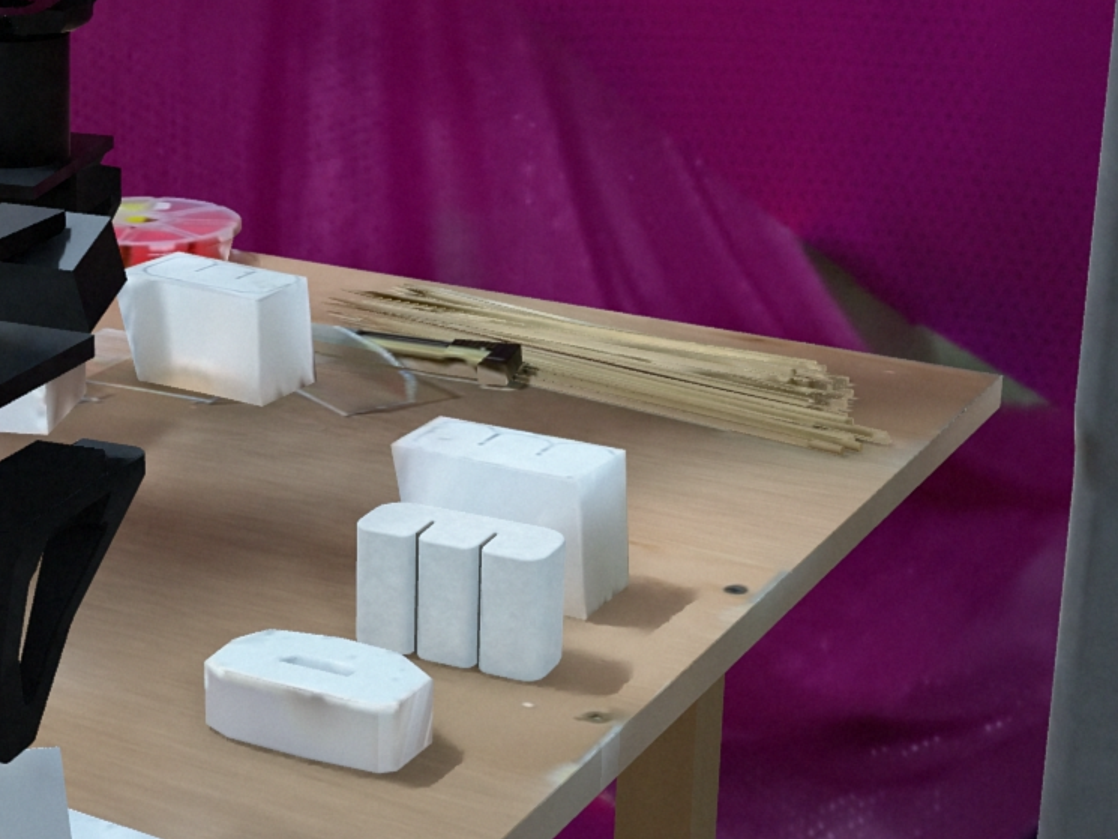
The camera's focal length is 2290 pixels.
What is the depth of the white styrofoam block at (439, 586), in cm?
78.2
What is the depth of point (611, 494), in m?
0.821
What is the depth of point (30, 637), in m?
0.568
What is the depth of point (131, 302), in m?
1.054
